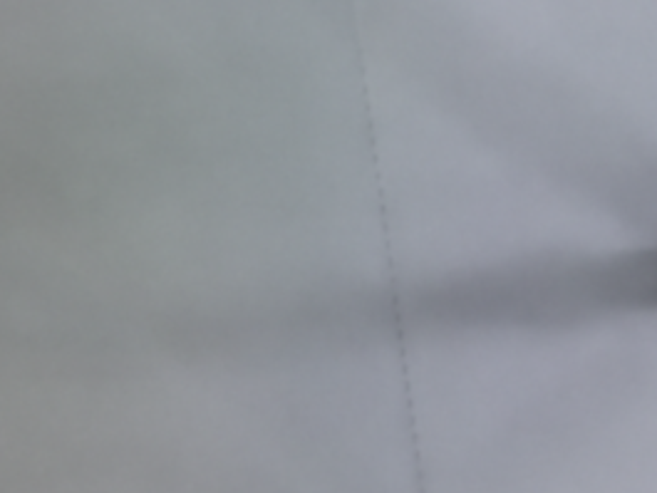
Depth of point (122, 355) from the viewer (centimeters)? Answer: about 69.6 cm
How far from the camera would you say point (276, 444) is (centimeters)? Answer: about 71.8 cm
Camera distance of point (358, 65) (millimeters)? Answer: about 496 mm
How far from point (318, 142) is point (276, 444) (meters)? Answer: about 0.263 m
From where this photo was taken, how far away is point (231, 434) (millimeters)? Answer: about 723 mm
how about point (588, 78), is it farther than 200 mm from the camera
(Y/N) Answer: Y
